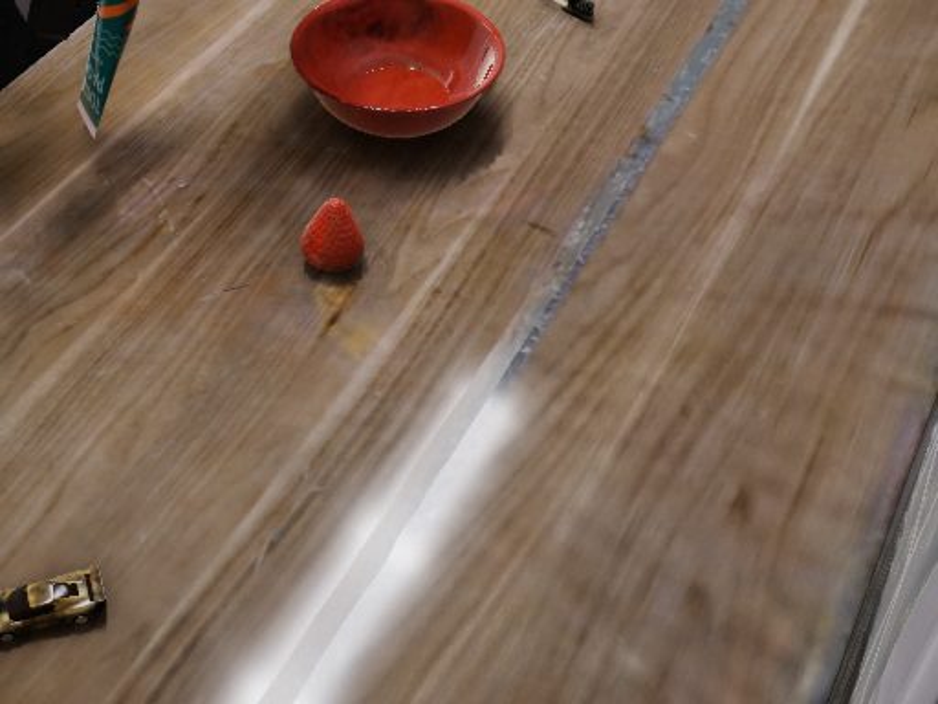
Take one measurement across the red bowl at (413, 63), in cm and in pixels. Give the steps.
Real span ≈ 15.4 cm
Opposite edges: (296, 69), (501, 69)
Span in pixels = 501 - 296 = 205 px
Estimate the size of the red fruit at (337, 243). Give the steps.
Real span ≈ 4.4 cm
Opposite edges: (312, 218), (357, 263)
Span in pixels = √((357 - 312)² + (263 - 218)²) = 64 px
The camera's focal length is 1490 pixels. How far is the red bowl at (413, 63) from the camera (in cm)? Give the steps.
Distance = focal length · real span / span in pixels = 1490 · 15.4 / 205 = 111.9 cm
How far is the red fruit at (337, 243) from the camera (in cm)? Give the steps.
Distance = focal length · real span / span in pixels = 1490 · 4.4 / 64 = 102.4 cm
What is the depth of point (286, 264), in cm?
104.4
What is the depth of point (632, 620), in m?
0.852
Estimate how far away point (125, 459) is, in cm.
91.5
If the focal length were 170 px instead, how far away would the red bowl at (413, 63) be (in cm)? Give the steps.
Distance = focal length · real span / span in pixels = 170 · 15.4 / 205 = 12.8 cm
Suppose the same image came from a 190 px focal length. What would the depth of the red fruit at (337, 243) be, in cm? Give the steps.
Distance = focal length · real span / span in pixels = 190 · 4.4 / 64 = 13.1 cm
